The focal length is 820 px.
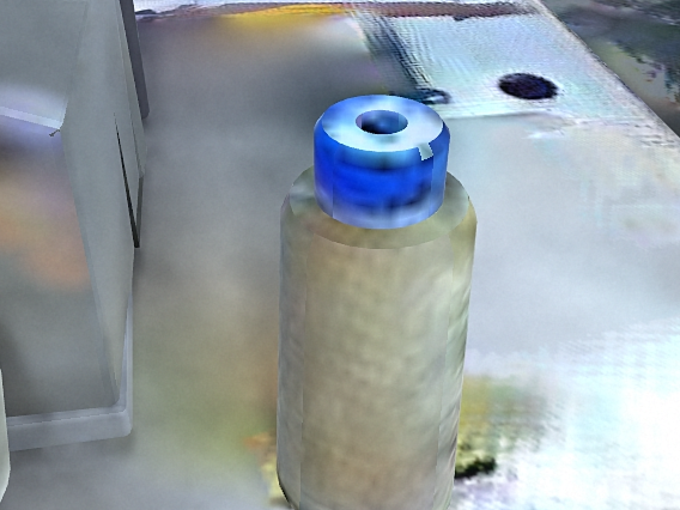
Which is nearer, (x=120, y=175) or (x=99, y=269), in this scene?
(x=99, y=269)

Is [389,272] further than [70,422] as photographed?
No

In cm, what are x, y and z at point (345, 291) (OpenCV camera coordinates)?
(0.1, 0.9, 19.2)

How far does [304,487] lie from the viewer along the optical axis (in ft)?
0.770

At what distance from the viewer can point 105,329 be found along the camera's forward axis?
0.235 metres

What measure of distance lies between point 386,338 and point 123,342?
11.1 centimetres

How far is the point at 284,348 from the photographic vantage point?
220mm

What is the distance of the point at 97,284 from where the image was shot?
0.225 metres

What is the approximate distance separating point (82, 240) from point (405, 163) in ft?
0.286

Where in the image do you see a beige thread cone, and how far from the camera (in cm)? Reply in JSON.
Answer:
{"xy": [384, 325], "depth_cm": 19.4}

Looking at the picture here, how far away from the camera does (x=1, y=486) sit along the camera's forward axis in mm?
188

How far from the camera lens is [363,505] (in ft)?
0.744

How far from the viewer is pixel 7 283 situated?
0.216 m

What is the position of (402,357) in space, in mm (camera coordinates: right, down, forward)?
(15, 25, 200)

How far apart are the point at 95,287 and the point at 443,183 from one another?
0.324 ft

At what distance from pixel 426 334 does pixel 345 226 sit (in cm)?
3.3

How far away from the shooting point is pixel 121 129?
30.6 centimetres

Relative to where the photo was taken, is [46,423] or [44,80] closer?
[44,80]
